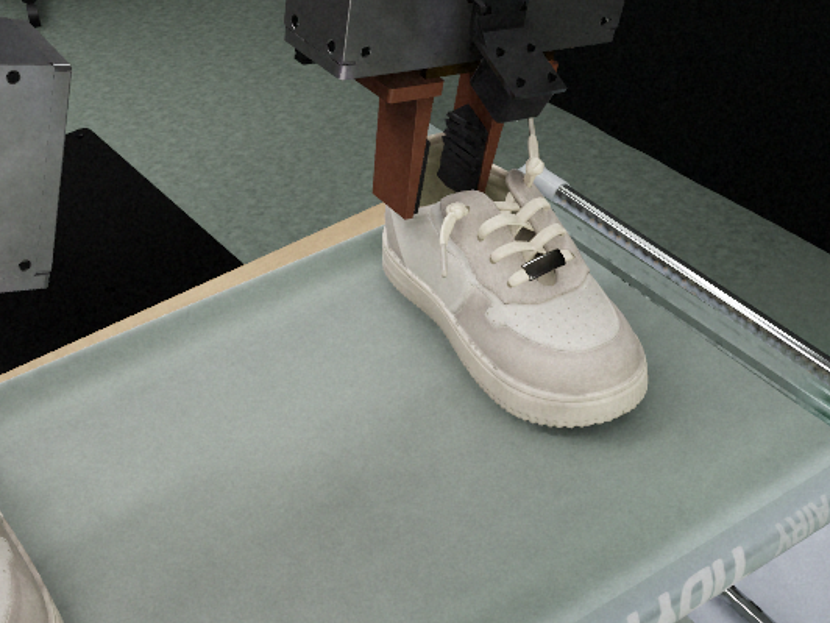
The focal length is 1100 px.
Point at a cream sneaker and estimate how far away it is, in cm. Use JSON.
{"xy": [573, 339], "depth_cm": 45.7}
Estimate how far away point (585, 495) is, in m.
0.442
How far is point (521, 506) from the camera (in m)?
0.441
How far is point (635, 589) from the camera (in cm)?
40.2
